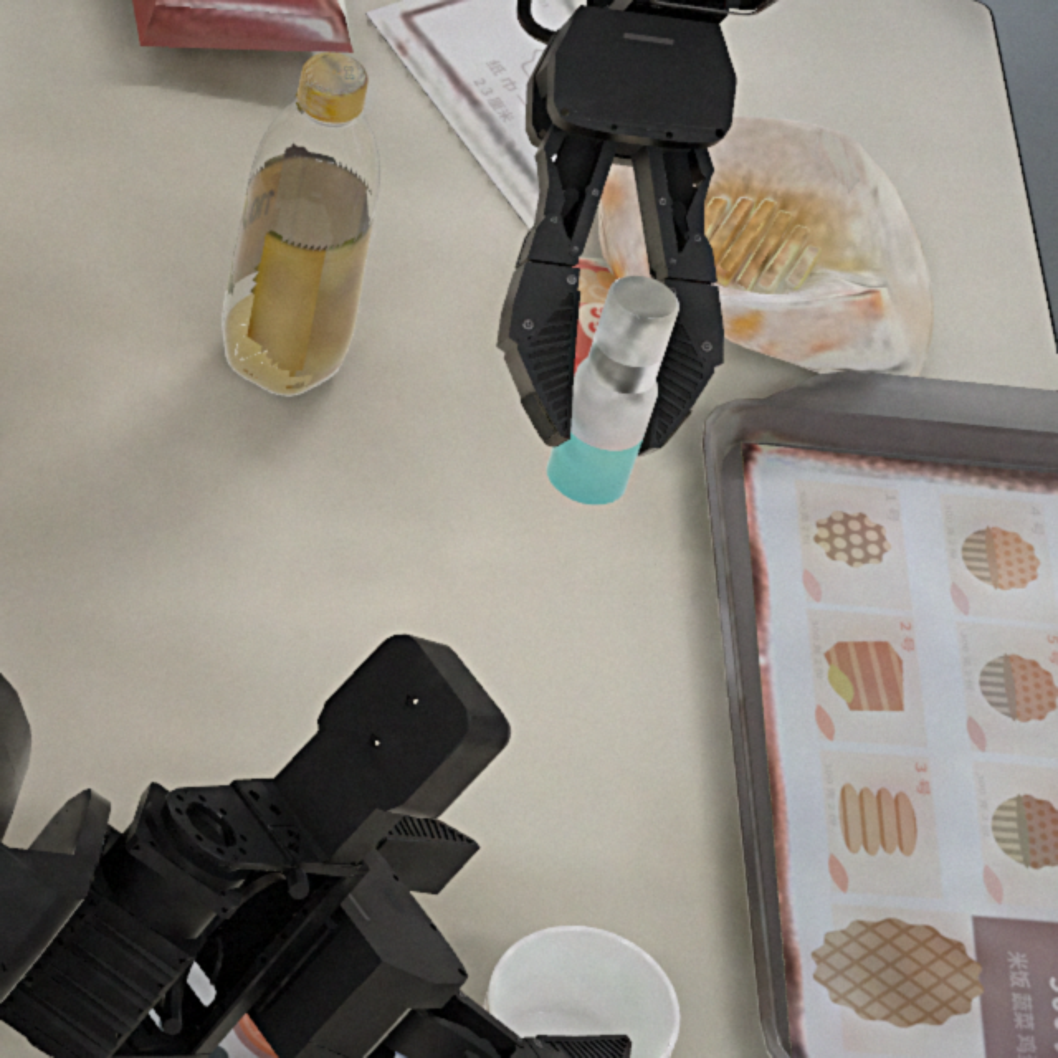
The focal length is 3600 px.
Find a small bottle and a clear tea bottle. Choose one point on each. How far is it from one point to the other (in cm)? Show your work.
Small bottle: pixel (592, 465), depth ≈ 154.0 cm
Clear tea bottle: pixel (305, 305), depth ≈ 168.3 cm
Difference across the image ≈ 15.3 cm
Depth difference = 168.3 − 154.0 = 14.3 cm
Total distance = √(difference across the image² + depth difference²) = √(15.3² + 14.3²) = 20.9 cm
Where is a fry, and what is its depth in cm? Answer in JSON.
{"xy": [752, 223], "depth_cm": 182.3}
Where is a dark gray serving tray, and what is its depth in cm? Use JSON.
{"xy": [1029, 422], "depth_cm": 179.0}
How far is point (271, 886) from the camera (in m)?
1.251
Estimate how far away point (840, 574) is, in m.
1.721
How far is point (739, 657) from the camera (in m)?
1.677
